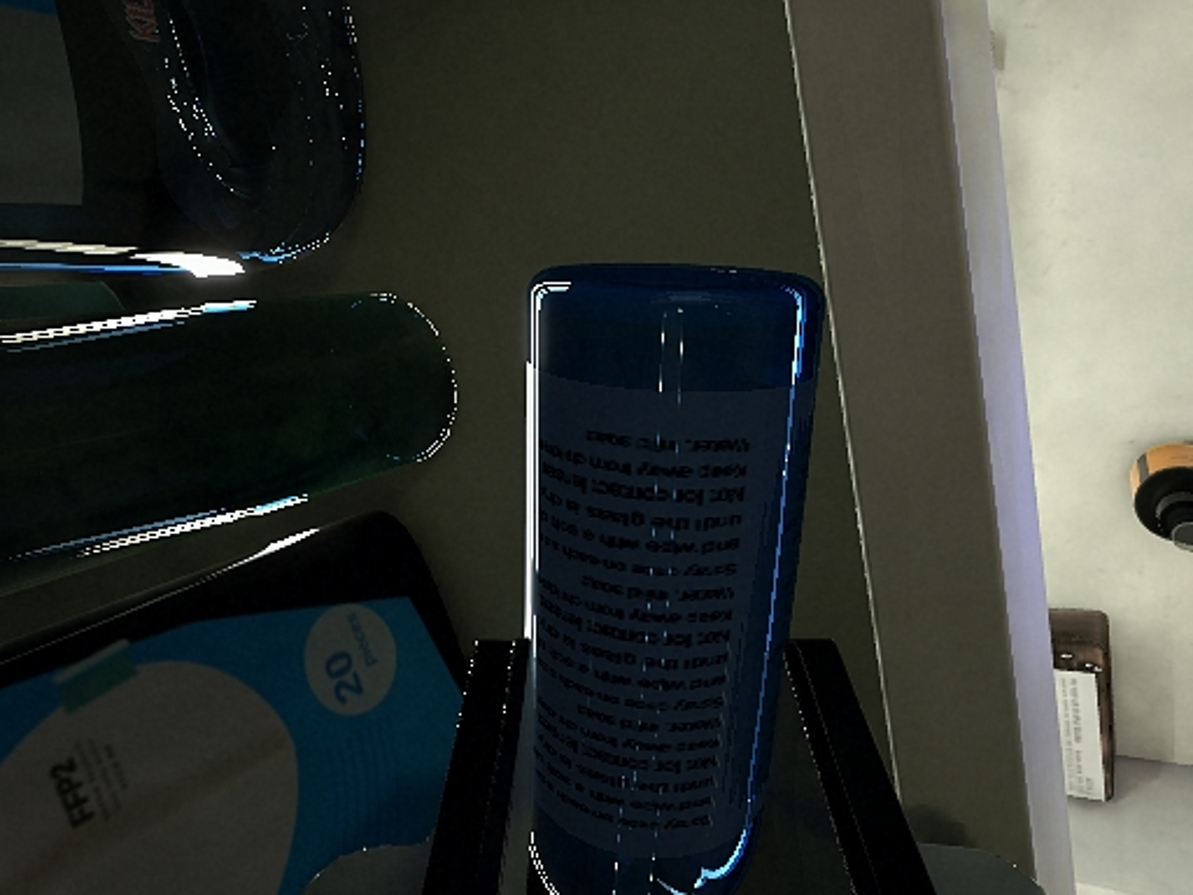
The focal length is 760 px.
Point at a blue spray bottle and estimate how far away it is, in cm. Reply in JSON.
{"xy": [665, 586], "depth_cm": 7.7}
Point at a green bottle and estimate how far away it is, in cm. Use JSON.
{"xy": [376, 388], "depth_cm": 13.6}
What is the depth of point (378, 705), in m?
0.150
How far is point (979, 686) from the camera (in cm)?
11.1
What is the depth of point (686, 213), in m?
0.118
